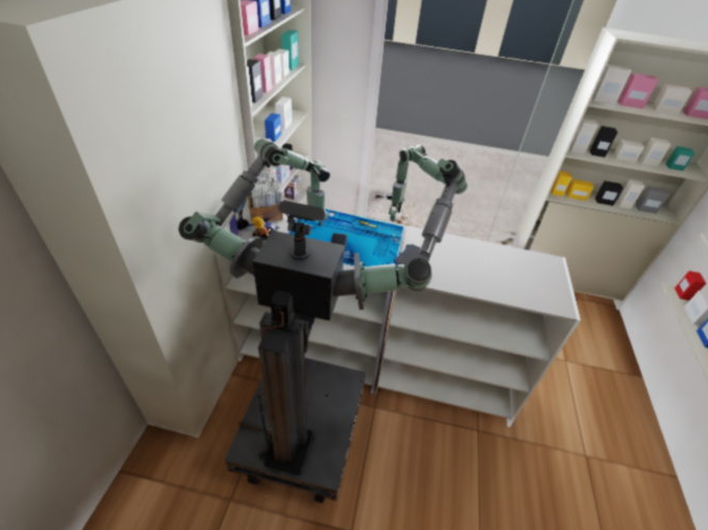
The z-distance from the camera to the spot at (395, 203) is 1.8 meters.
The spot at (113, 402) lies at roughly 2.1 meters from the camera.
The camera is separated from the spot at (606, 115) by 2.4 meters.
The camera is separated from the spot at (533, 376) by 2.2 meters.
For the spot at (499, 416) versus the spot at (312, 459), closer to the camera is the spot at (312, 459).
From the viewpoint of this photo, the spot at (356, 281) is 1.4 meters away.
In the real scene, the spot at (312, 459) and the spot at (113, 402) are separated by 1.0 meters, point to point.
